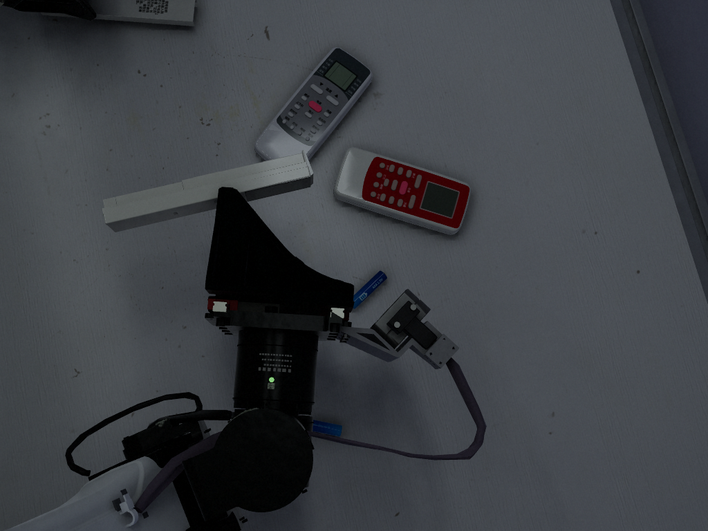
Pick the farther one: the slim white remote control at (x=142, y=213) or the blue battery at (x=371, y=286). blue battery
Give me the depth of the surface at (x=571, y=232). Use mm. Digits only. 717
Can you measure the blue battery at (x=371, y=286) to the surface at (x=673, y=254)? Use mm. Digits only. 302
